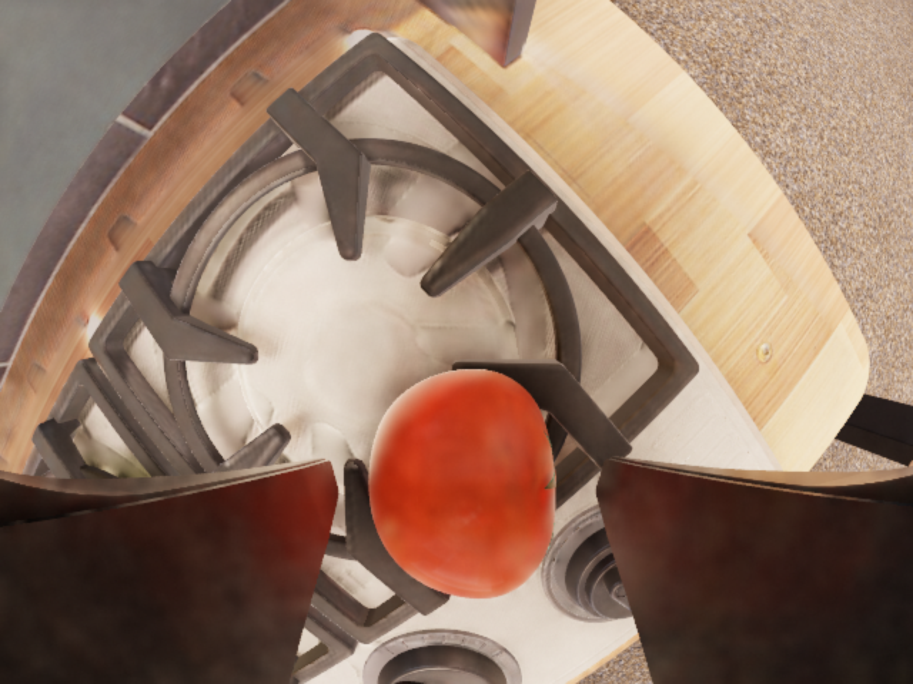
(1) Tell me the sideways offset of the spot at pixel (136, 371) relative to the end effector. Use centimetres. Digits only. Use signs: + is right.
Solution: -10.8
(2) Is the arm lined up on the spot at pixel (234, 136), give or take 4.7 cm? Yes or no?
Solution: No.
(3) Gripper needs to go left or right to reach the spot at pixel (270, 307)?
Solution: left
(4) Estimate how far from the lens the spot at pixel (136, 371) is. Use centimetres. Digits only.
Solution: 12.1
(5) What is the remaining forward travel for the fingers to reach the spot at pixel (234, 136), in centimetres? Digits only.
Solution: 8.1
